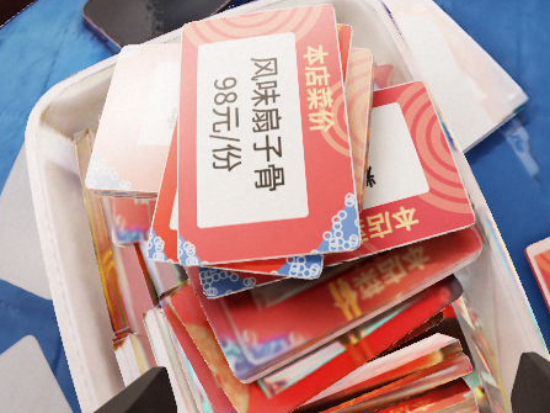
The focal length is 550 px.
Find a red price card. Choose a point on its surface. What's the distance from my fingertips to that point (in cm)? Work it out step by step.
Where the fingertips would meet: pixel (342, 386), depth ≈ 11.4 cm
Red price card: pixel (268, 86), depth ≈ 17.1 cm
Ahead = object depth - fingertip depth = 17.1 - 11.4 = 5.7 cm
Right of the fingertips ≈ -2.2 cm
Down from the fingertips ≈ -8.2 cm
Total distance = √(ahead² + right² + down²) = √(5.7² + (-2.2)² + (-8.2)²) = 10.2 cm
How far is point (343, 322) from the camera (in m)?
0.17
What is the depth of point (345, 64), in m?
0.17
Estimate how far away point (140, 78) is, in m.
0.18
